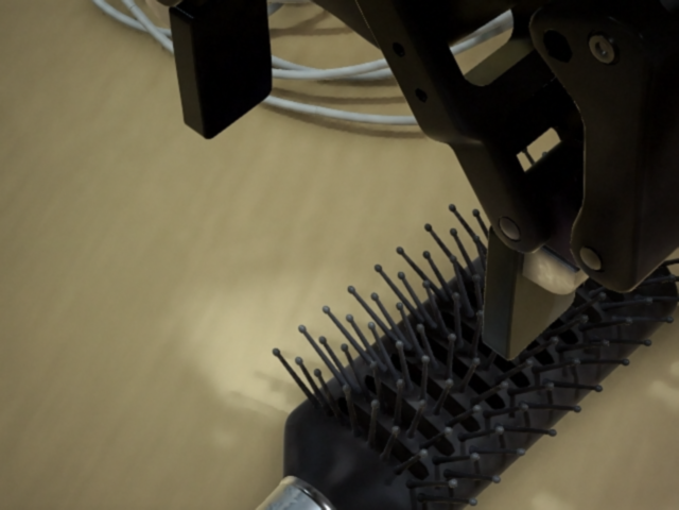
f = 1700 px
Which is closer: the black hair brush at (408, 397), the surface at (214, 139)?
the black hair brush at (408, 397)
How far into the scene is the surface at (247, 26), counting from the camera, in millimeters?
367 mm
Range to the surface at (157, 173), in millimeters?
479 mm
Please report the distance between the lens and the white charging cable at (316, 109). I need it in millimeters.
487 mm
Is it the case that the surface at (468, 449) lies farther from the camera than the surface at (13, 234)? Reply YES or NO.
NO
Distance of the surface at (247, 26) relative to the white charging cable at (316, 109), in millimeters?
121 mm
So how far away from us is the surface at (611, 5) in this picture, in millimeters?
254 mm
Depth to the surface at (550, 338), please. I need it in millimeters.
415 mm
